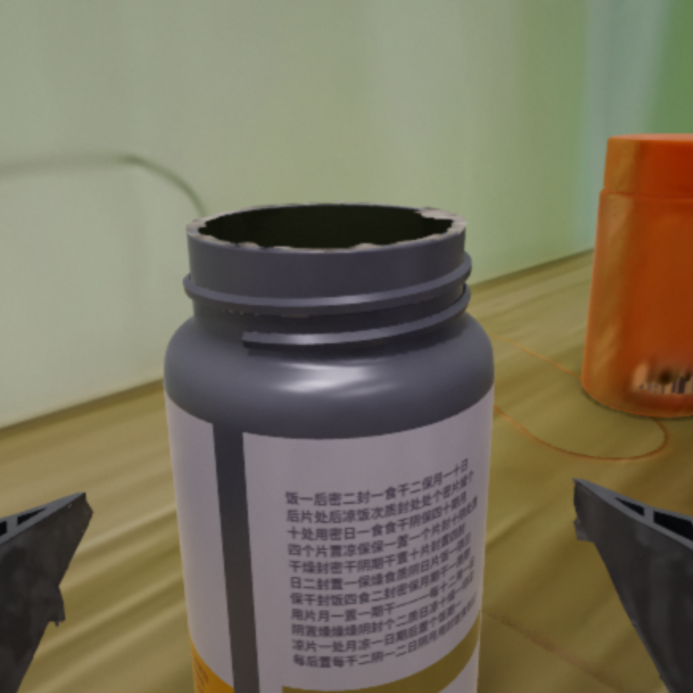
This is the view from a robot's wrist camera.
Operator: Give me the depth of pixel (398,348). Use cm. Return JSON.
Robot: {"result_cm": 9.1}
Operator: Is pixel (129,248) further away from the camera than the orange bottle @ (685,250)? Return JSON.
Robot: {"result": true}
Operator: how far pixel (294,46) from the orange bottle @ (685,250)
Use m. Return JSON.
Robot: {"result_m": 0.196}
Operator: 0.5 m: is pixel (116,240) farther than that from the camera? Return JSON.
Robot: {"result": false}
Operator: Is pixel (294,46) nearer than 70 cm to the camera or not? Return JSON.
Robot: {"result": true}
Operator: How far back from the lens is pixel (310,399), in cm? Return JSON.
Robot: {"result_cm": 8.6}
